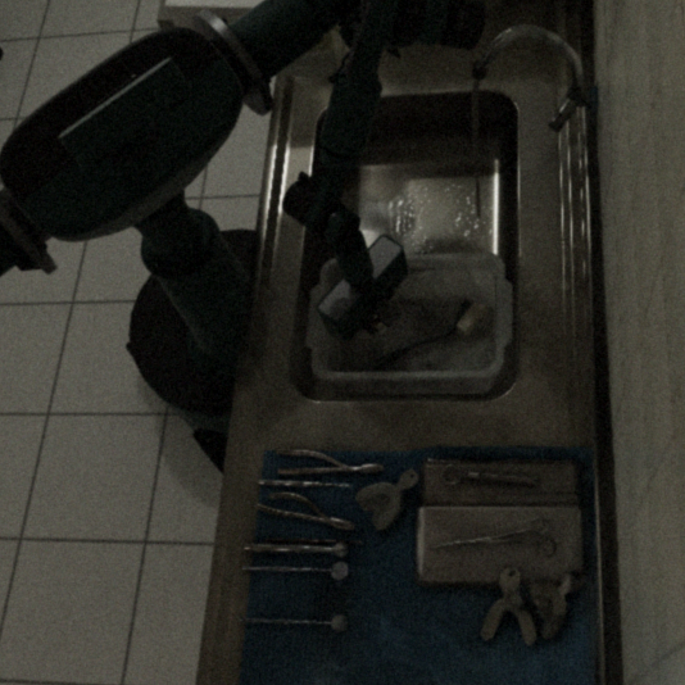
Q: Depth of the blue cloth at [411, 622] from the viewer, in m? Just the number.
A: 1.22
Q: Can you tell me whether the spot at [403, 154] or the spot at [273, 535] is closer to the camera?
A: spot at [273, 535]
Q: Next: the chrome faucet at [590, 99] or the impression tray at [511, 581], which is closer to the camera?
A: impression tray
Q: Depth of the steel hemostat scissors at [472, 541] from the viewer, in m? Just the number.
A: 1.23
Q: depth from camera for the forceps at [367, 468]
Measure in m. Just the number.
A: 1.31
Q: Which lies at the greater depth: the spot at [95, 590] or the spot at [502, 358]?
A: spot at [95, 590]
